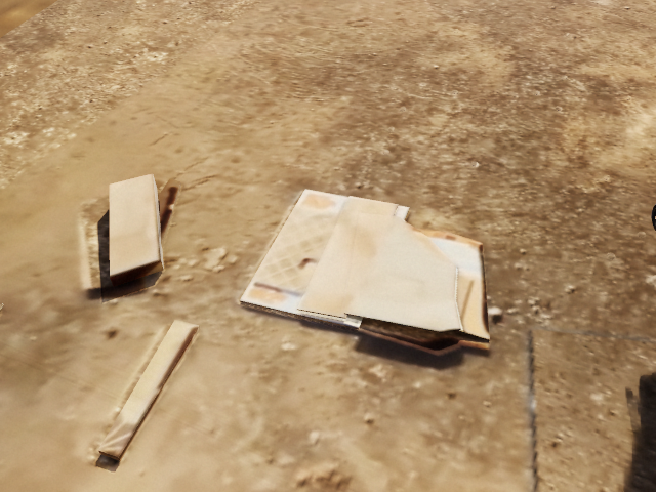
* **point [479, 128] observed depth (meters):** 1.51
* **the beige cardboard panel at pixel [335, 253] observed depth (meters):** 1.25
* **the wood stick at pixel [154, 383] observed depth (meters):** 1.06
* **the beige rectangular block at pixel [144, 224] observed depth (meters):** 1.29
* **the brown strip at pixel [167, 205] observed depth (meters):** 1.36
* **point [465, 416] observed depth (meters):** 1.01
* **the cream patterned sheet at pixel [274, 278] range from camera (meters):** 1.22
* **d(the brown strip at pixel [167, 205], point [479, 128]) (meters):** 0.72
